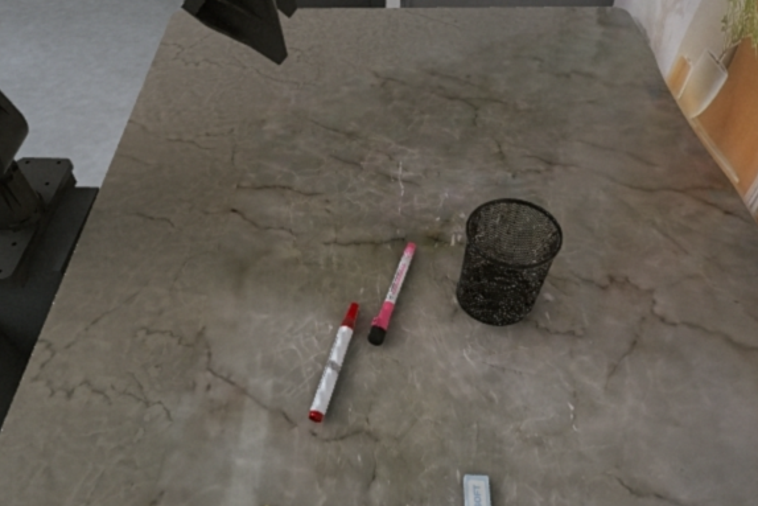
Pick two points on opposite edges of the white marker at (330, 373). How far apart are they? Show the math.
True span: about 9.9 cm
Edges: (314, 421), (347, 327)
Span in pixels = sqrt((347 - 314)^2 + (421 - 327)^2) = 100 px
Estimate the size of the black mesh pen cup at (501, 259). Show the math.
True span: about 12.7 cm
Edges: (474, 318), (529, 202)
Span in pixels = sqrt((529 - 474)^2 + (318 - 202)^2) = 128 px
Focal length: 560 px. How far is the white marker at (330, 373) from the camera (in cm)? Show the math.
Depth = focal length * true span / span in pixels = 560 * 9.9 / 100 = 55.4 cm
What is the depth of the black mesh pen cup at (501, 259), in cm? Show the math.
Depth = focal length * true span / span in pixels = 560 * 12.7 / 128 = 55.6 cm
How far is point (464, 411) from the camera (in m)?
0.521
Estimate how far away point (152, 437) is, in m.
0.507
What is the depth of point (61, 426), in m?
0.514
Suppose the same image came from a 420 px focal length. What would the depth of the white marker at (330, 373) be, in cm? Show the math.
Depth = focal length * true span / span in pixels = 420 * 9.9 / 100 = 41.6 cm
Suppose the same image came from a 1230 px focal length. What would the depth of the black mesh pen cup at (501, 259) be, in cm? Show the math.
Depth = focal length * true span / span in pixels = 1230 * 12.7 / 128 = 122.0 cm
